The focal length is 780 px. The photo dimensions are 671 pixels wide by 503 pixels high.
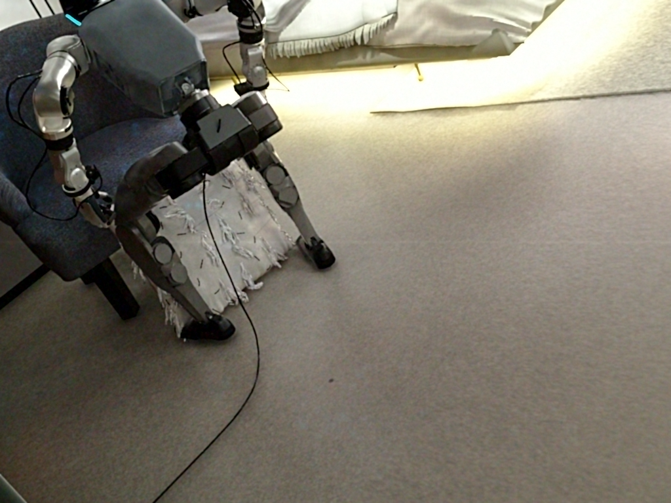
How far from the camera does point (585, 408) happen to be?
1.412m

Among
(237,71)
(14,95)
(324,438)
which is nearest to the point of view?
(324,438)

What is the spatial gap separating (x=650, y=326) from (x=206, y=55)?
266.2 cm

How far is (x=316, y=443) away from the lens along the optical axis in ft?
5.266

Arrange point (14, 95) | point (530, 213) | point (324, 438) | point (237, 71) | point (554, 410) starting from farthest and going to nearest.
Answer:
point (237, 71) → point (14, 95) → point (530, 213) → point (324, 438) → point (554, 410)

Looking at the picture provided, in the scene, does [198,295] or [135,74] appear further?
[198,295]

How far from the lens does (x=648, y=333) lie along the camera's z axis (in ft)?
4.917

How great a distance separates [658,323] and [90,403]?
4.638 ft

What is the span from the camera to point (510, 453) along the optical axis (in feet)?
4.580

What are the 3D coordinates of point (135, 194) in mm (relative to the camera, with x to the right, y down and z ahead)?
(-451, -129, 1748)

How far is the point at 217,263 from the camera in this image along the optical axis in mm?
2097

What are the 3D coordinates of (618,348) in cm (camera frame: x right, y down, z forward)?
(54.7, 18.8, 149.7)

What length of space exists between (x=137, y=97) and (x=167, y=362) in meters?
0.732

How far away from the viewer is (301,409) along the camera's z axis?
67.36 inches

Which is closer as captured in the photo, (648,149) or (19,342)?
(648,149)

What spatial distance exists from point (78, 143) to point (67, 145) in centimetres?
95.4

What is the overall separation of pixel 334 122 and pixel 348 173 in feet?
1.534

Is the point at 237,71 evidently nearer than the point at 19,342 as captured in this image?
No

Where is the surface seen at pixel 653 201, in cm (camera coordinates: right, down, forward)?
(74.8, -11.8, 182.2)

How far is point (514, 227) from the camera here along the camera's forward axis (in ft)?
6.410

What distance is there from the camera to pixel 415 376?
1.654m

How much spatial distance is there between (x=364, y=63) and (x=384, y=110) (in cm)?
21.0

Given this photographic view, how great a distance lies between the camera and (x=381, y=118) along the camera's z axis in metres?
2.821
